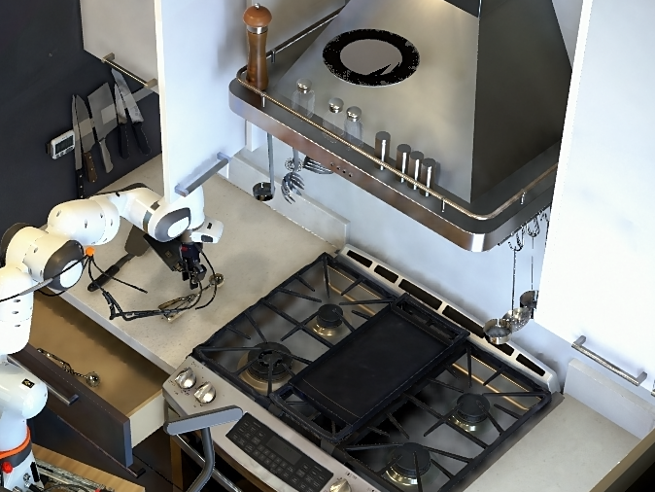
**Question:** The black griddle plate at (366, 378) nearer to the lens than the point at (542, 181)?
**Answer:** no

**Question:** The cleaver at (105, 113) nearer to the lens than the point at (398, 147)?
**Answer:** no

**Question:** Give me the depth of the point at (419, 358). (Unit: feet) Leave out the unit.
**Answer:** 14.1

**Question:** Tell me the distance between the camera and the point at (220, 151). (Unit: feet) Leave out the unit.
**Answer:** 13.6

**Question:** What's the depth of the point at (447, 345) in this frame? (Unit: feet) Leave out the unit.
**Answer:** 14.2

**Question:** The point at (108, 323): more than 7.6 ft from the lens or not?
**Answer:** yes

